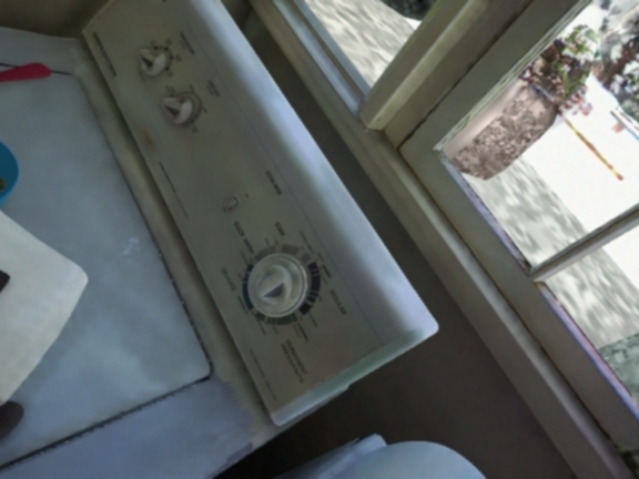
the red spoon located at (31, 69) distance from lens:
0.586m
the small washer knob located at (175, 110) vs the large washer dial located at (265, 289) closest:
The large washer dial
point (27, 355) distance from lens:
0.167m
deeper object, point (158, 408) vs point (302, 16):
Point (302, 16)
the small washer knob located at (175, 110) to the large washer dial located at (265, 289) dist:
0.283m
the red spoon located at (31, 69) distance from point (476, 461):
0.884m
